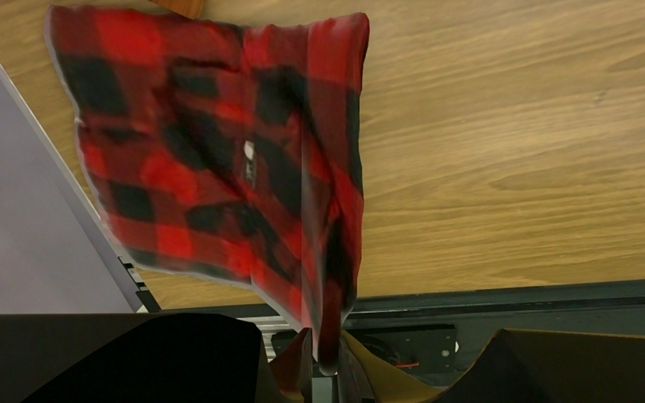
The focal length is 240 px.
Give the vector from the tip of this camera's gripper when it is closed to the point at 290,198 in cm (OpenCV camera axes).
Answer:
(-2.5, -5.8, 5.3)

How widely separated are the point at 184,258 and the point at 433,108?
261 mm

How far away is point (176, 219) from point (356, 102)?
21.1 cm

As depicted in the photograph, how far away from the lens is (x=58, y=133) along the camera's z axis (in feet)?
0.686

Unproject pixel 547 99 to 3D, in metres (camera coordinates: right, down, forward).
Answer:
(0.151, -0.069, 0.164)

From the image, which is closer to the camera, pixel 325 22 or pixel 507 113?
pixel 325 22

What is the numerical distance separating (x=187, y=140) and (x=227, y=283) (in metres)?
0.150

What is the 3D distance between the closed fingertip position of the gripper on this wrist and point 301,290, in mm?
92

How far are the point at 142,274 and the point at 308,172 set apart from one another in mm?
259

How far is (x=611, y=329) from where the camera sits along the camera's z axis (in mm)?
237

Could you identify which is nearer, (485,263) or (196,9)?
(196,9)

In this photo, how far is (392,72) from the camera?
0.166 m

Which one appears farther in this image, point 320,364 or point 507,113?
point 507,113

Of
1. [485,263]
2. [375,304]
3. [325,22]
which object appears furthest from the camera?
[375,304]

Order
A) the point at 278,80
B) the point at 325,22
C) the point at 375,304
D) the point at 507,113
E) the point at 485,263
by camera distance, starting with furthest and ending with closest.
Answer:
the point at 375,304, the point at 485,263, the point at 507,113, the point at 278,80, the point at 325,22

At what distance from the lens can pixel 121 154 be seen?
0.669 ft

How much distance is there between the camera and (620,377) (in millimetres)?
13

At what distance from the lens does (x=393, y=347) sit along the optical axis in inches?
10.54

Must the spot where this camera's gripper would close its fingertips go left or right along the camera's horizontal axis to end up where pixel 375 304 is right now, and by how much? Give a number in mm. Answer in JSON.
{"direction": "right", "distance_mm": 52}

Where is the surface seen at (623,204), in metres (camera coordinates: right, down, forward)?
(0.234, 0.002, 0.190)

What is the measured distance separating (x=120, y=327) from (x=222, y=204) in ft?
0.713

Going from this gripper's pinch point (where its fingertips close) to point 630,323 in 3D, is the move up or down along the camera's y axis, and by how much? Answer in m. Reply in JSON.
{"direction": "down", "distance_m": 0.059}

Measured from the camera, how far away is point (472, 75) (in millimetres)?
162

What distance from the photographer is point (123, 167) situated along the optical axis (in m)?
0.209

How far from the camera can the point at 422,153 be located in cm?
18.8

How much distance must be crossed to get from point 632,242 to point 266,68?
31.7cm

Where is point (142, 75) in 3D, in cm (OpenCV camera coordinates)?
(-13.0, -9.0, 17.5)
